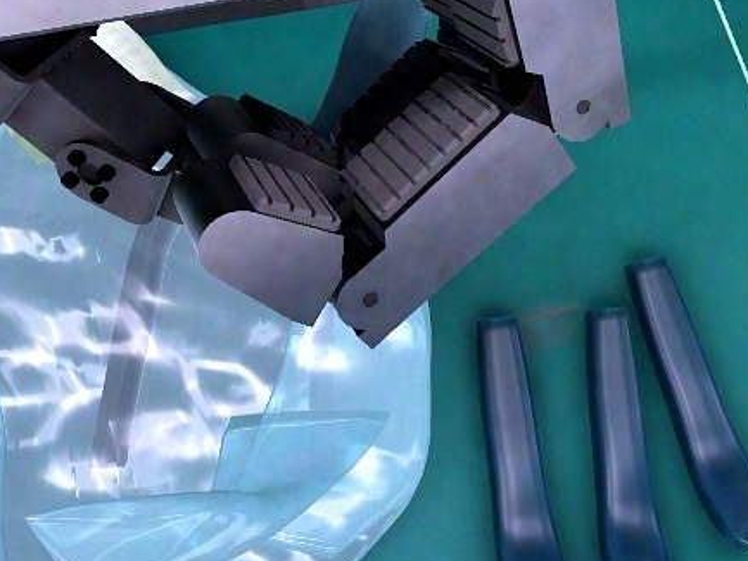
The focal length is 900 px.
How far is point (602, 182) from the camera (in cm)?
42.0
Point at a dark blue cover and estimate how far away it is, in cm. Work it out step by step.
Location: (669, 315)
Opposite edges: (670, 418), (719, 397)
Apparent size = √((719 − 670)² + (418 − 397)²) = 53 px
Physical size ≈ 2.3 cm
Distance from the camera = focal length × physical size / apparent size = 900 × 2.3 / 53 = 39.1 cm
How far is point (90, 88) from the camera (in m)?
0.214
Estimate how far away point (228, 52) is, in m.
0.413
